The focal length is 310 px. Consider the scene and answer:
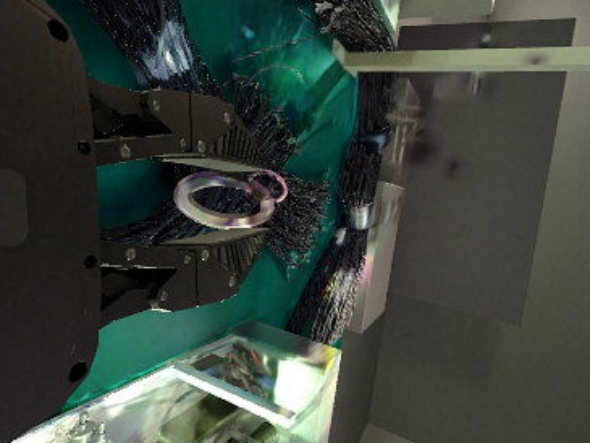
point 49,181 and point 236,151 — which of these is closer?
point 49,181

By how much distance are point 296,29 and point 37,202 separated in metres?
0.578

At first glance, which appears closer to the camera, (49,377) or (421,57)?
(49,377)

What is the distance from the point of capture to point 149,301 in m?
0.122

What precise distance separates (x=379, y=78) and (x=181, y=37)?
60.0cm

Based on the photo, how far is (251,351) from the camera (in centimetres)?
51.8

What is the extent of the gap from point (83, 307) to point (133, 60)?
0.308 meters

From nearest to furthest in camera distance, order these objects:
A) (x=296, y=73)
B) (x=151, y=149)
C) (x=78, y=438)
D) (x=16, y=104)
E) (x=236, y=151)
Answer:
(x=16, y=104) < (x=151, y=149) < (x=236, y=151) < (x=78, y=438) < (x=296, y=73)

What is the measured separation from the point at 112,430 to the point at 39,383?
1.348ft

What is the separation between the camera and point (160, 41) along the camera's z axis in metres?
0.305

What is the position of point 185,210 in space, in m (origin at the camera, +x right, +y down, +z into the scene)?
(-0.058, -0.008, 0.214)

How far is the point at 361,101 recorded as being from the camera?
0.752 metres

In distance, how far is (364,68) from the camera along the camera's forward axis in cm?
66.2

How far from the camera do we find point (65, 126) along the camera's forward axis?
0.244 feet

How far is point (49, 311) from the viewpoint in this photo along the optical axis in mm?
73

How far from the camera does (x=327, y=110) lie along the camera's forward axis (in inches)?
26.24

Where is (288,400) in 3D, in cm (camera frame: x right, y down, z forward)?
(1.1, 26.3, 48.0)
